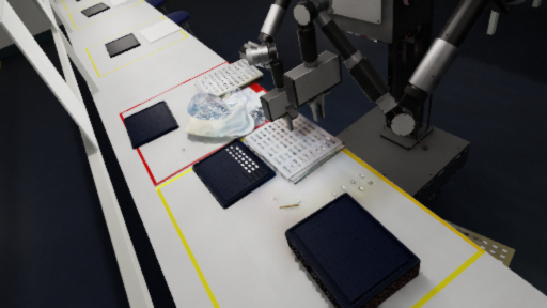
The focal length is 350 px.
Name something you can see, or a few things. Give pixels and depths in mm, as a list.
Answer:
- empty dark tray (340, 242): 832 mm
- dark slotted tray (222, 170): 1185 mm
- flat rectangular slab (272, 144): 1209 mm
- dark trays (412, 274): 776 mm
- black tray (154, 126): 1475 mm

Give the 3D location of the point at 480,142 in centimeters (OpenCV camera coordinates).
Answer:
(120.0, -6.5, 201.6)

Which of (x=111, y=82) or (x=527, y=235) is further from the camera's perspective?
(x=111, y=82)

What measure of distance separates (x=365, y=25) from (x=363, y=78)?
35.9cm

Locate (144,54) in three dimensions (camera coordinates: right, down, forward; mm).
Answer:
(-778, -604, 2098)

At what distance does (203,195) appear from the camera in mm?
1135

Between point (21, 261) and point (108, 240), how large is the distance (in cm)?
55.8

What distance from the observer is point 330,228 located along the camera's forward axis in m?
0.866

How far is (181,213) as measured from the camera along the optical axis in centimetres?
109.8

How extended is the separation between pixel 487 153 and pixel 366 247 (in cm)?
152.4

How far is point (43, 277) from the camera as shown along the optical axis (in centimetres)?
199.3

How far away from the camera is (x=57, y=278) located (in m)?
1.966

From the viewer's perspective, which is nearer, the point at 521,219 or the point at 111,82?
the point at 521,219

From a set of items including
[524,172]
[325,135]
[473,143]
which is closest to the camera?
[325,135]

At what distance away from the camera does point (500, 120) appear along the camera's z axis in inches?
82.97

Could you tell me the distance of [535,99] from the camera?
216.7 cm

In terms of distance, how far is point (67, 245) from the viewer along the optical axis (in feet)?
6.993

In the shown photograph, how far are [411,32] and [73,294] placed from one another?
6.767 ft
